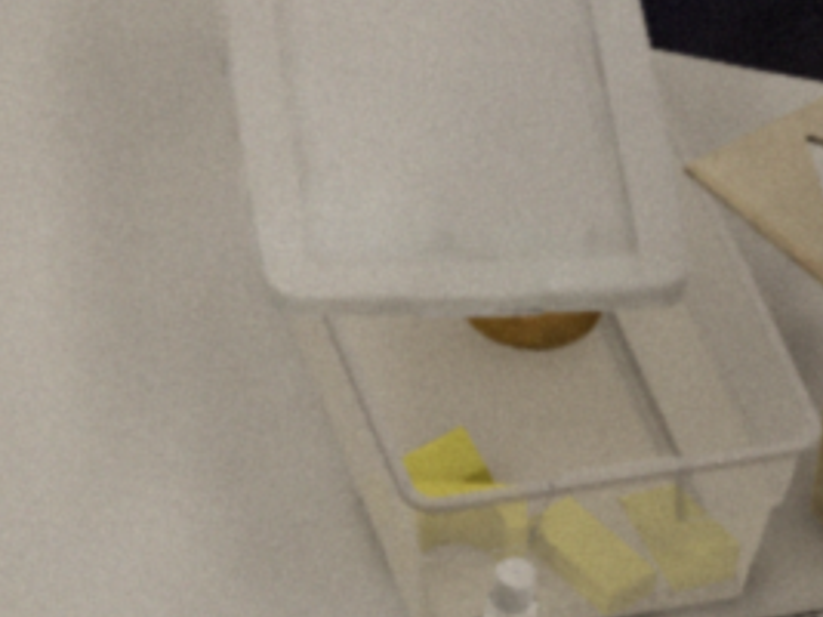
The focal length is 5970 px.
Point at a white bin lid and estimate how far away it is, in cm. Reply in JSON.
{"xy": [371, 29], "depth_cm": 286.5}
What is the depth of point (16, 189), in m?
2.944
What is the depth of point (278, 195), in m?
2.762
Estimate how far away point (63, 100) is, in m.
2.997
